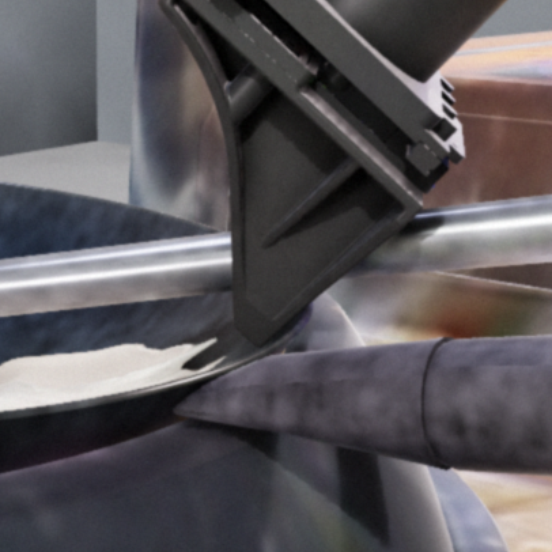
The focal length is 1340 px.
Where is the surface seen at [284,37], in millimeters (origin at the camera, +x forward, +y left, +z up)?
(402, -3, 72)

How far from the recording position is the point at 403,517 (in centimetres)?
41.3

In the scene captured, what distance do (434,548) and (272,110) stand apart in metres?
0.15

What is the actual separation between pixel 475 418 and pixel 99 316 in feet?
0.94

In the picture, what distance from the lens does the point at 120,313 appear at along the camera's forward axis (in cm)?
56.9

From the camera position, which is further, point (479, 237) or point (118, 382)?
point (118, 382)

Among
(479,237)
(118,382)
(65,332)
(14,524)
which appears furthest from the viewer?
(65,332)

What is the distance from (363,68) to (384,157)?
3.7cm

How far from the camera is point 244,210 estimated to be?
429 millimetres

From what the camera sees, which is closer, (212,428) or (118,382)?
(212,428)

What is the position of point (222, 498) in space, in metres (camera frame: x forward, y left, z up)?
(0.347, 0.014, -0.057)

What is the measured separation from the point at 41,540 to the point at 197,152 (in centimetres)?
75.1

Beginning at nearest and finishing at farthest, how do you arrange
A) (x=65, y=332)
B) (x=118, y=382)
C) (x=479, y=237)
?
(x=479, y=237) < (x=118, y=382) < (x=65, y=332)

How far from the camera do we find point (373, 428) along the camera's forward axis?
0.33m

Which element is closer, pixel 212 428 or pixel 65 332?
pixel 212 428

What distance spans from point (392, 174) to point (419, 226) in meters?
0.03

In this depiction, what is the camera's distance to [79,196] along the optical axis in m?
0.62

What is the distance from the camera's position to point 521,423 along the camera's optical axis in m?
0.31

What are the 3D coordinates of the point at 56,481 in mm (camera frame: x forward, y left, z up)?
(324, 53, -49)

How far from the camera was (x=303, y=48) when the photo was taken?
1.386ft

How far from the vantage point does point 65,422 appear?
32.8 centimetres

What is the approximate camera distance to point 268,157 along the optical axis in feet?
1.38

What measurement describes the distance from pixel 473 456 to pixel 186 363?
20.7 centimetres
